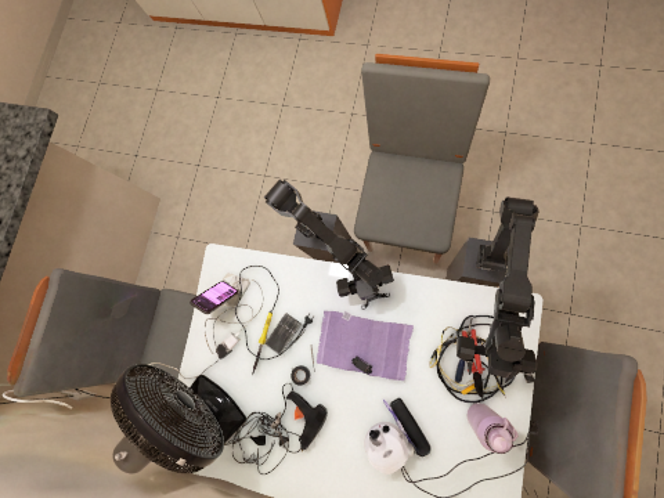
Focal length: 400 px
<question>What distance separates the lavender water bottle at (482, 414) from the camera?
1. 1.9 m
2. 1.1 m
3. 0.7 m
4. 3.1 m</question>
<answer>2.</answer>
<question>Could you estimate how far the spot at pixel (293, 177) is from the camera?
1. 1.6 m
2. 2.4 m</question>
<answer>2.</answer>
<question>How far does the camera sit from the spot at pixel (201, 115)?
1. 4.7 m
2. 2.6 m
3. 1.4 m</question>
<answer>2.</answer>
